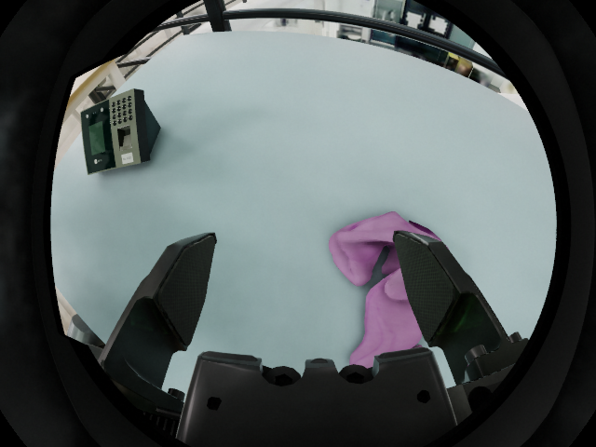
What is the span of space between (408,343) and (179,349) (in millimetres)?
232

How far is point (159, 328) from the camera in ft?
0.206

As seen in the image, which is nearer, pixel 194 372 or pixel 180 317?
pixel 194 372

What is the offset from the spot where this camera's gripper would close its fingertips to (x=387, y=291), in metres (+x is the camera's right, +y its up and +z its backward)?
(0.088, -0.063, -0.120)

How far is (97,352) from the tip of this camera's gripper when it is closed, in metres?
0.446

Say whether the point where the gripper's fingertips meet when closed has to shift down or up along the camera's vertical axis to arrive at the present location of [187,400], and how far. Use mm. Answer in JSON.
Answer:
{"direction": "down", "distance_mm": 16}

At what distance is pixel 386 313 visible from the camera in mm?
234

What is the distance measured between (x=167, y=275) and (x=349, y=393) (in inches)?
2.45

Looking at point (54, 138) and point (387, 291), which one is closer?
point (54, 138)

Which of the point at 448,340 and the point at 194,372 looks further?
the point at 448,340

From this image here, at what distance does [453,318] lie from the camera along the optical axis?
0.061 metres

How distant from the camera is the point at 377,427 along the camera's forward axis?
20mm

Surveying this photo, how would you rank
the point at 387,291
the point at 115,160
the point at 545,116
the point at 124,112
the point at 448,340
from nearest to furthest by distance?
the point at 545,116
the point at 448,340
the point at 387,291
the point at 124,112
the point at 115,160

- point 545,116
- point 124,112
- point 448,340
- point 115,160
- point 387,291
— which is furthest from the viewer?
point 115,160

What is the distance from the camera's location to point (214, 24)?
633 mm

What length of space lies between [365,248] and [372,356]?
0.119 metres

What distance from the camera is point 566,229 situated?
0.008m

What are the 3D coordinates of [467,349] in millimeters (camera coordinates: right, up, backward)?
(51, -38, -53)

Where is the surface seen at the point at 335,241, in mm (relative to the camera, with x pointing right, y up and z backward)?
(44, -21, -281)

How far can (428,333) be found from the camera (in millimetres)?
69

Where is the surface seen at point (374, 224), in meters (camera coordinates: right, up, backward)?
(0.087, -0.002, -0.265)

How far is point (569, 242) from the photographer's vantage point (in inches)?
0.33

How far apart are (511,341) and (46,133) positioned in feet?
0.281

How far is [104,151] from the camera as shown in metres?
0.324

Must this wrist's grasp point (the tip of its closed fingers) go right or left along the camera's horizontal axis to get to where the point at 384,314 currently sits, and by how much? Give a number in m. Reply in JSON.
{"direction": "right", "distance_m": 0.088}

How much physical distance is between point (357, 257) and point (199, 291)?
203mm

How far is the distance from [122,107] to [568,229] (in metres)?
0.466
